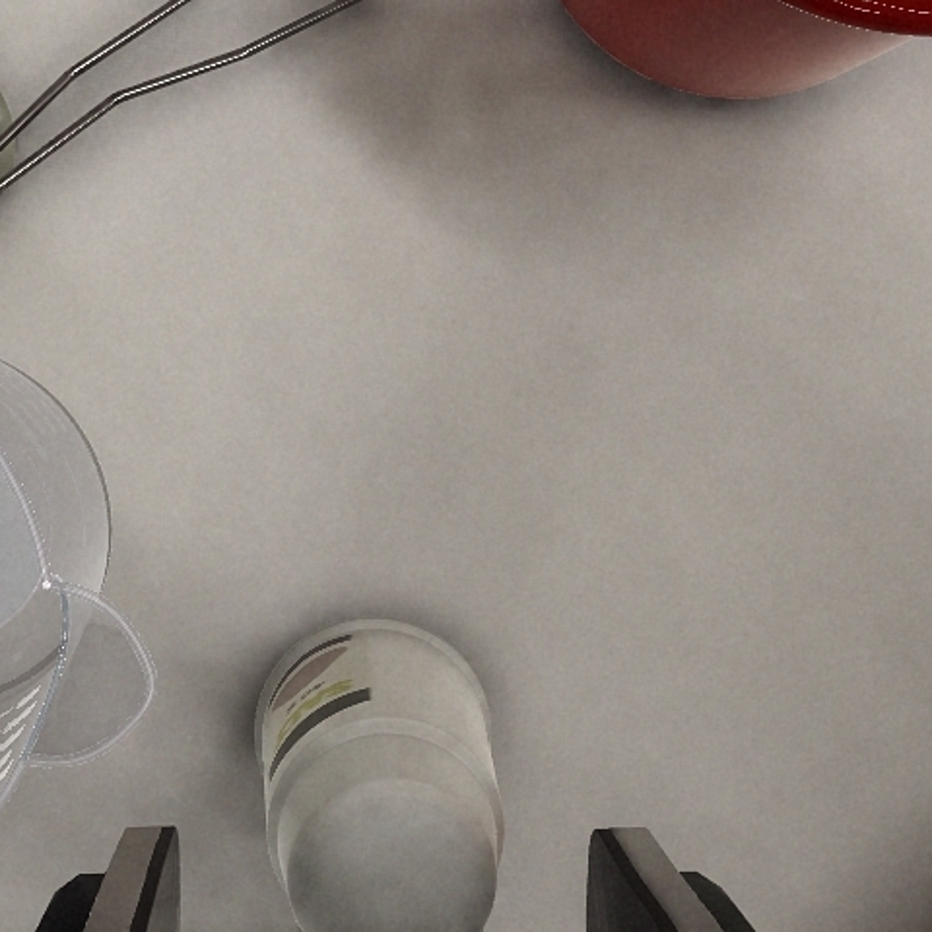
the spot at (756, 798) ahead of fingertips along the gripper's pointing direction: 3 inches.
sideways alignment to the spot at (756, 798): Right by 3 inches.
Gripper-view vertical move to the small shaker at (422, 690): Up.
